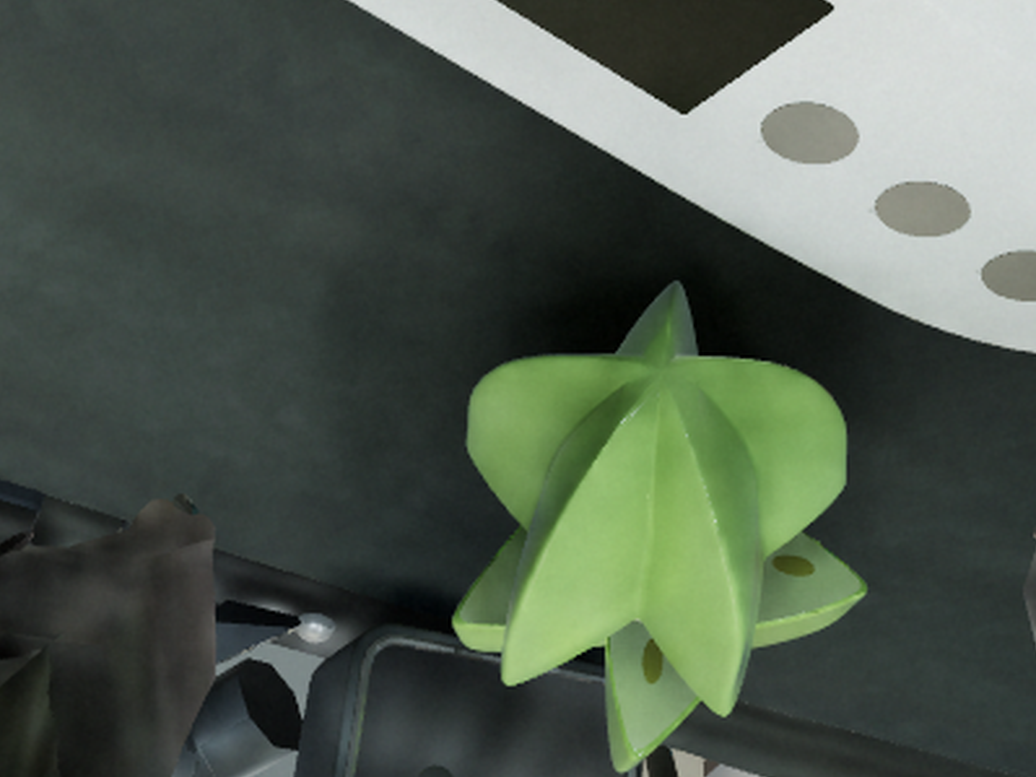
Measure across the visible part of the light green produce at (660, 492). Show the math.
Physical size ≈ 4.2 cm
Edges: (475, 466), (817, 515)
Apparent size = √((817 − 475)² + (515 − 466)²) = 345 px
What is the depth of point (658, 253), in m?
0.19
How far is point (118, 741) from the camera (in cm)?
10.0
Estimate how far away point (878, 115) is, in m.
0.14
